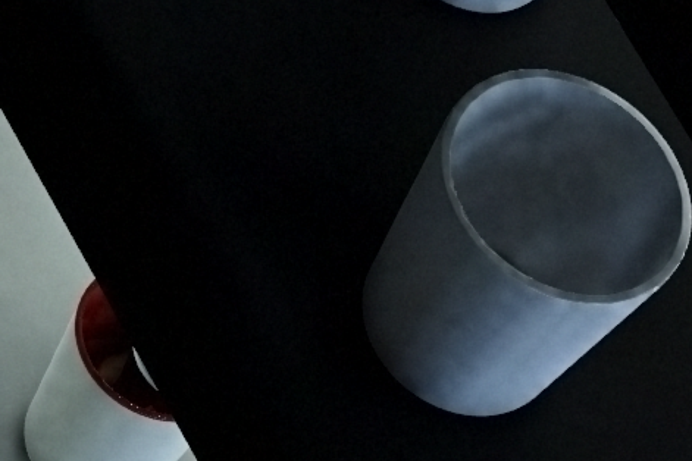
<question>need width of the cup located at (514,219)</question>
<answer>It's about 8cm across.</answer>
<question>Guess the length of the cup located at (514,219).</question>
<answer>It's 12cm long.</answer>
